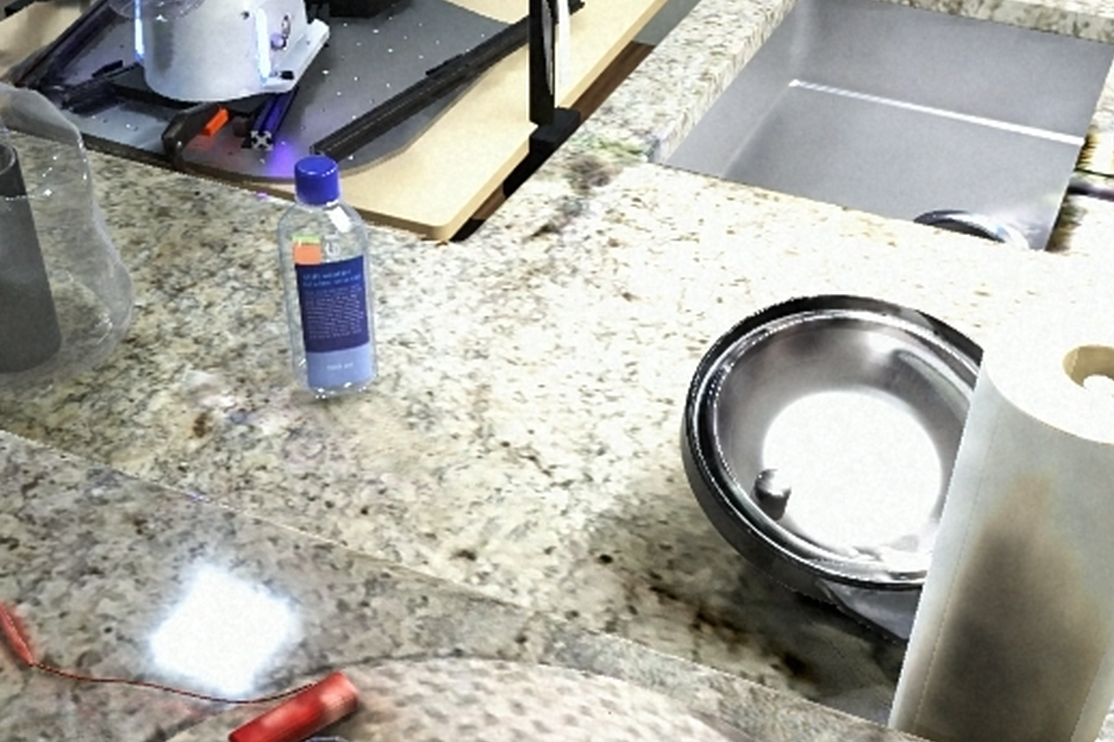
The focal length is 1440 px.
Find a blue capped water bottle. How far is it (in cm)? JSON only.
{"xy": [315, 323], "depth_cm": 103.4}
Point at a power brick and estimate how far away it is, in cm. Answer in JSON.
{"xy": [370, 1], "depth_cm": 169.7}
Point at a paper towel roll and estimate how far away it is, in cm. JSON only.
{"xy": [1026, 558], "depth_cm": 66.3}
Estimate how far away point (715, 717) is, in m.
0.707
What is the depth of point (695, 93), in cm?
149.1
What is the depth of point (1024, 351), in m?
0.659
